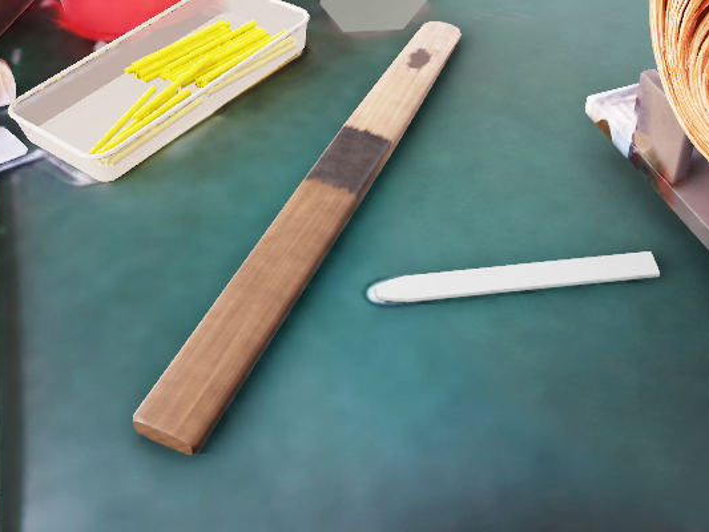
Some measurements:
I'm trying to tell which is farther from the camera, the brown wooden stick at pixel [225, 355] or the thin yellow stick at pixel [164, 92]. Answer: thin yellow stick
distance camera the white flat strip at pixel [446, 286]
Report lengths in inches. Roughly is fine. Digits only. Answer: 14
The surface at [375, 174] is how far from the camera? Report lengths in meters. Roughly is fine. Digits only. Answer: 0.41
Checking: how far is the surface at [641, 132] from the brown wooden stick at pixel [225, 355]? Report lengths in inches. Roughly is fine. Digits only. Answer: 7
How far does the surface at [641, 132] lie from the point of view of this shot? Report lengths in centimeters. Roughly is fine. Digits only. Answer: 36
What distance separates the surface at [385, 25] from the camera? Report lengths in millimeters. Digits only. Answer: 506
